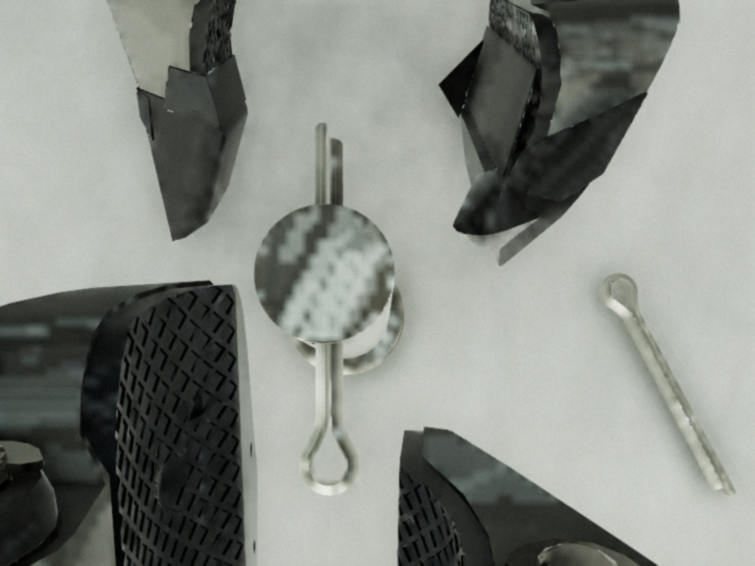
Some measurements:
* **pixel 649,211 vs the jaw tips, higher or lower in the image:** higher
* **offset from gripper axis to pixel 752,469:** 9.0 cm right, then 2.5 cm down
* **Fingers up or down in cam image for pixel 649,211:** up
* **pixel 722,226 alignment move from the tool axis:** 8.7 cm right, then 2.8 cm up
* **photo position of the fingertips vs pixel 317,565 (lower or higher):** higher
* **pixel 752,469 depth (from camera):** 15.7 cm
